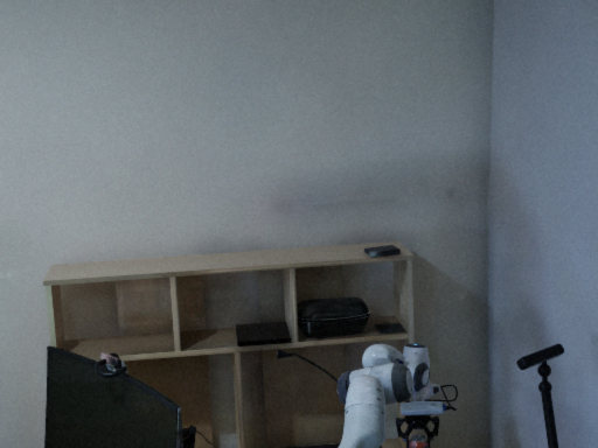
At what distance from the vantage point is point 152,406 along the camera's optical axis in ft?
10.23

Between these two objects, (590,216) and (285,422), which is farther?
(285,422)

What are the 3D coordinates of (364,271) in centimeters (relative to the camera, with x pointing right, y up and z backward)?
(23.9, -17.2, -396.2)

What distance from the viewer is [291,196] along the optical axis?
3882mm

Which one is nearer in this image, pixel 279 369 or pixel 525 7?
pixel 525 7

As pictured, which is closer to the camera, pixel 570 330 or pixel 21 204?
pixel 570 330

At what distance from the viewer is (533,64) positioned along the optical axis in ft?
11.32

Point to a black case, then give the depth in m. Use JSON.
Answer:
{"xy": [333, 319], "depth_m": 3.681}

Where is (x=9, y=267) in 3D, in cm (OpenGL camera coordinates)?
(-100.8, -15.3, -380.6)

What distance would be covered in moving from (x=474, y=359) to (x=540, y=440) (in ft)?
1.83

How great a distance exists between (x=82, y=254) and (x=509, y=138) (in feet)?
5.03

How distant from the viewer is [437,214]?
395.8 cm

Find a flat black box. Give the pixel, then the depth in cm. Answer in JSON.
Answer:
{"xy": [250, 335], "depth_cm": 372.6}

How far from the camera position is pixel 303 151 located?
3.86m

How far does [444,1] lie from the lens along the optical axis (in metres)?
3.83

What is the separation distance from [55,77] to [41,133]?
0.20m

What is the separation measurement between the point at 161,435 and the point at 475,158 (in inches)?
62.17

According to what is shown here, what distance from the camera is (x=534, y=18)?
134.58 inches

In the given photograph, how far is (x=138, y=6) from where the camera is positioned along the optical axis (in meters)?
3.71
